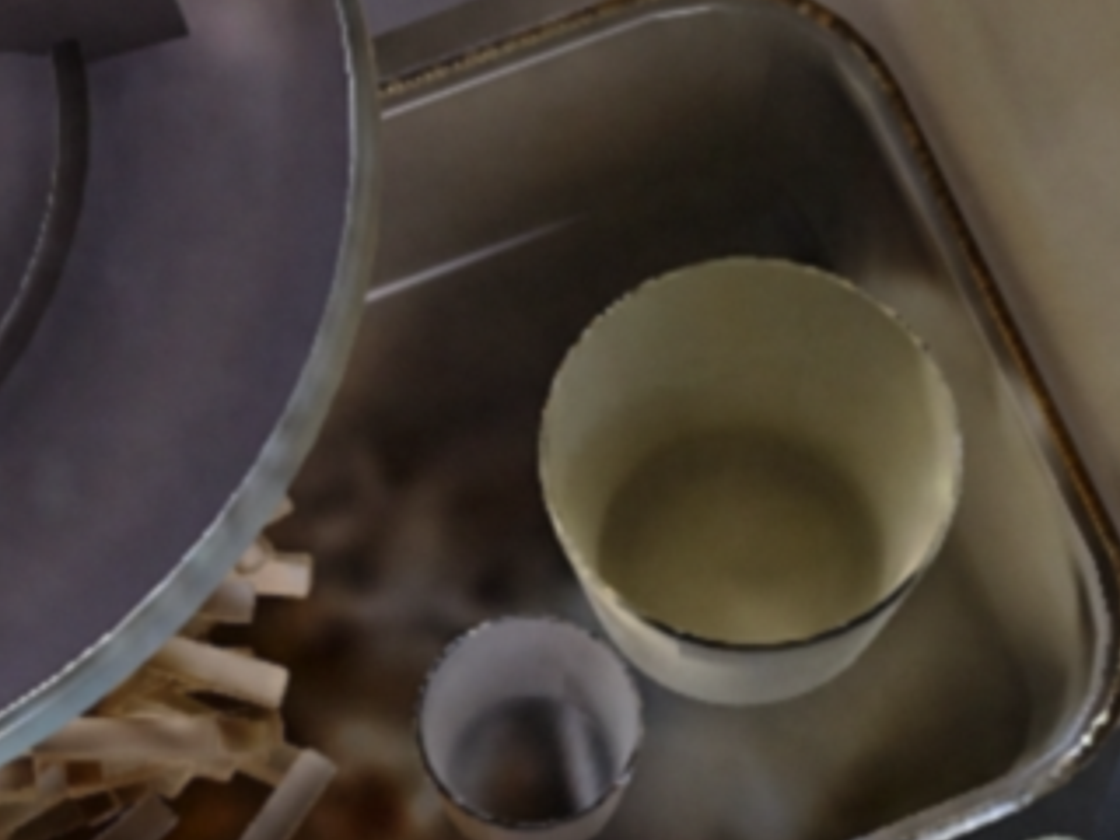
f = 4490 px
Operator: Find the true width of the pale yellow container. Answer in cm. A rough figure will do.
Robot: It's about 8 centimetres across.
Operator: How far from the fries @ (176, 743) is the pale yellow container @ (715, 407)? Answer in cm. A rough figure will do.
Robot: Around 13 centimetres.
